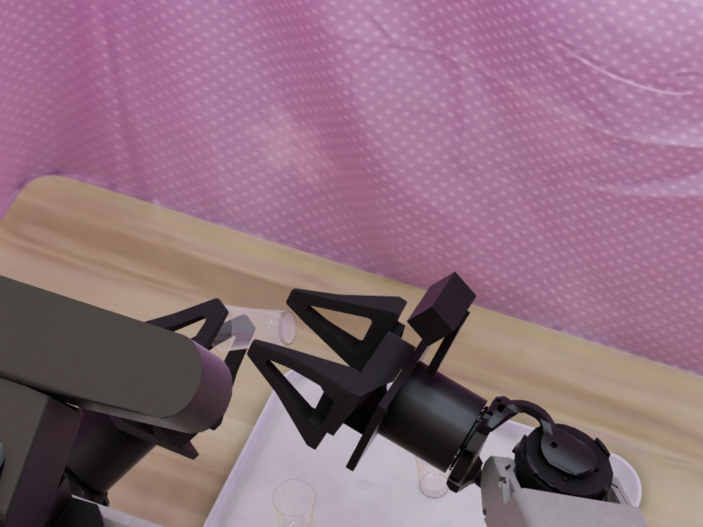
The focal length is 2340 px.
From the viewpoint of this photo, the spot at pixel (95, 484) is 5.3 ft away.
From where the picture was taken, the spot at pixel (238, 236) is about 6.6 ft away.
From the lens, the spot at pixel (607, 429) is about 6.2 ft away.
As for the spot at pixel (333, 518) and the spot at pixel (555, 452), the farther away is the spot at pixel (333, 518).
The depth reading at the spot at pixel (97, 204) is 6.7 ft.
